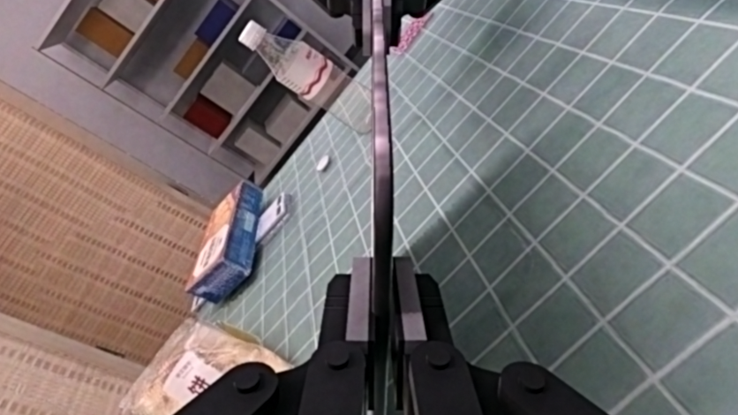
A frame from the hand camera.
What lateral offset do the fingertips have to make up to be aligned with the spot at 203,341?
Left by 173 mm

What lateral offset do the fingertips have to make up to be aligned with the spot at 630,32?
Right by 207 mm

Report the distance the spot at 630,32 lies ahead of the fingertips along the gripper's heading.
About 270 mm

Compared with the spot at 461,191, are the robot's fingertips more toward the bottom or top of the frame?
Bottom

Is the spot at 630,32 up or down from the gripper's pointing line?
Up

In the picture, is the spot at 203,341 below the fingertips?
Yes

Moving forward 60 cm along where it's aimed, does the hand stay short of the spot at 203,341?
No

